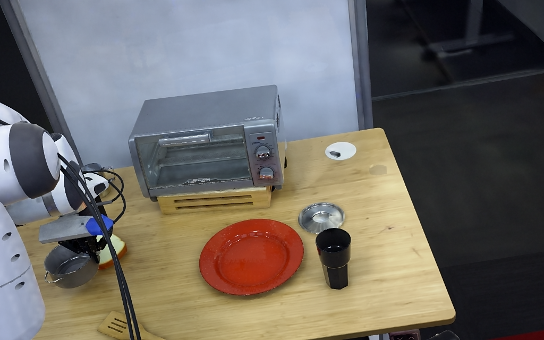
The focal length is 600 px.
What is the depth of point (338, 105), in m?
2.030
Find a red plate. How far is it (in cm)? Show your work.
Location: (256, 270)
Edge pixels: (199, 257), (303, 257)
Span in the image = 303 - 199 = 104 px
True span ≈ 25.7 cm
Distance from the camera = focal length · true span / span in the image = 600 · 25.7 / 104 = 148.3 cm
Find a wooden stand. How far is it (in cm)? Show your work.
Location: (168, 205)
Edge pixels: (158, 203), (270, 196)
Span in the image = √((270 - 158)² + (203 - 196)²) = 112 px
True span ≈ 30.9 cm
Distance from the camera = focal length · true span / span in the image = 600 · 30.9 / 112 = 165.5 cm
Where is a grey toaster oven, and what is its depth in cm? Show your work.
Location: (236, 131)
Edge pixels: (130, 154), (285, 136)
Span in the image = √((285 - 130)² + (154 - 136)²) = 156 px
True span ≈ 41.4 cm
Distance from the camera = focal length · true span / span in the image = 600 · 41.4 / 156 = 159.2 cm
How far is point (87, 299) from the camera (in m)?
1.446
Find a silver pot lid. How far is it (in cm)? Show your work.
Location: (321, 214)
Edge pixels: (299, 223), (343, 210)
Span in the image = √((343 - 299)² + (223 - 210)²) = 46 px
True span ≈ 12.1 cm
Distance from the camera = focal length · true span / span in the image = 600 · 12.1 / 46 = 157.8 cm
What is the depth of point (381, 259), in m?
1.410
